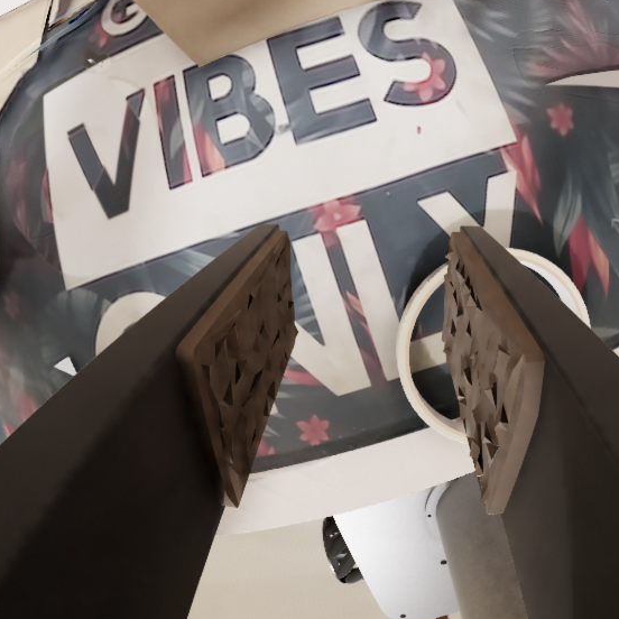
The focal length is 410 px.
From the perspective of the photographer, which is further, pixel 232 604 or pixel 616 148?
pixel 232 604

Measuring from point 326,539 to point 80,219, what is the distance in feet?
2.87

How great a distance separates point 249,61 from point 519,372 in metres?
0.19

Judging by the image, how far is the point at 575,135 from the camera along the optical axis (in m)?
0.15

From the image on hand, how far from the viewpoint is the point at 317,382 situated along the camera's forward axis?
180 mm

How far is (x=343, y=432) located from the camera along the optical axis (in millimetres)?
181

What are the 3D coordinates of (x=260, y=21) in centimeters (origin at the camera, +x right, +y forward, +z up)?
(-2.6, 14.9, 12.3)

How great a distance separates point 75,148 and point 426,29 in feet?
0.62

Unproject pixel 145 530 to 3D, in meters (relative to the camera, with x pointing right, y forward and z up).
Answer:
(-0.015, 0.032, -0.020)

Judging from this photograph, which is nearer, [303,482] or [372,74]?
[372,74]

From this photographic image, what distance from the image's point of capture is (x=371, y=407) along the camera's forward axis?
0.18 meters

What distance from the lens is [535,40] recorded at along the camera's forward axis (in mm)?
146

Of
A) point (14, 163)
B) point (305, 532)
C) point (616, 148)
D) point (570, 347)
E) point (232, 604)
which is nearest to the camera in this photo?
point (570, 347)

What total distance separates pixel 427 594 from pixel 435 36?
878 mm

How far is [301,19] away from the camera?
156 mm

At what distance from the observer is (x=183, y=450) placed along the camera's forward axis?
0.04 m

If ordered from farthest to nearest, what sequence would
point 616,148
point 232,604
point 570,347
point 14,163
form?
point 232,604 > point 14,163 > point 616,148 > point 570,347

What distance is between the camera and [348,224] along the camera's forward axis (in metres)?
0.17

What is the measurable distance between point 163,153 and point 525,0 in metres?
0.20

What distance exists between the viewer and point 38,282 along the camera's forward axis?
0.656 feet

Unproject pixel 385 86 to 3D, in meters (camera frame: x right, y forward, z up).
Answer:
(0.031, 0.161, 0.097)

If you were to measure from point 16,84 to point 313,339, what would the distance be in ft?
0.79

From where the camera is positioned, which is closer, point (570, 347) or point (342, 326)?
point (570, 347)
